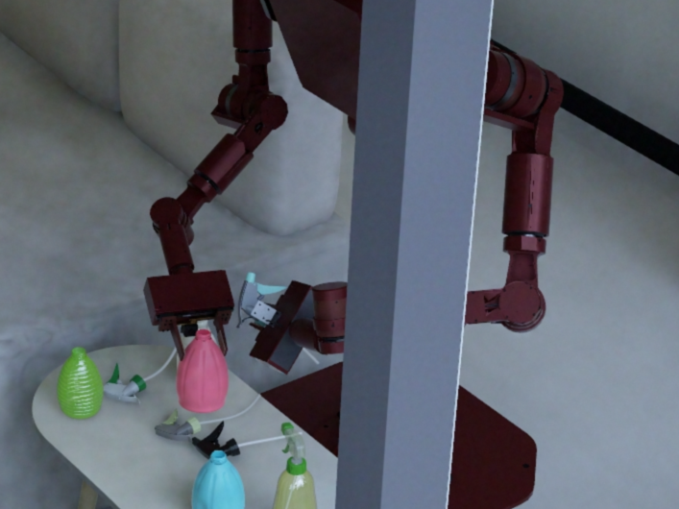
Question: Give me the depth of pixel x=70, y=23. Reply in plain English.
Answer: Pixel x=70, y=23 lies at roughly 15.2 ft from the camera.

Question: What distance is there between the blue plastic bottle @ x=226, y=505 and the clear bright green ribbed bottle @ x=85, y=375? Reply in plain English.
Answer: The clear bright green ribbed bottle @ x=85, y=375 lies at a distance from the blue plastic bottle @ x=226, y=505 of about 1.4 ft.

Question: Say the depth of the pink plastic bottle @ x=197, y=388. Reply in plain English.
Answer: In camera coordinates, the pink plastic bottle @ x=197, y=388 has a depth of 11.1 ft.

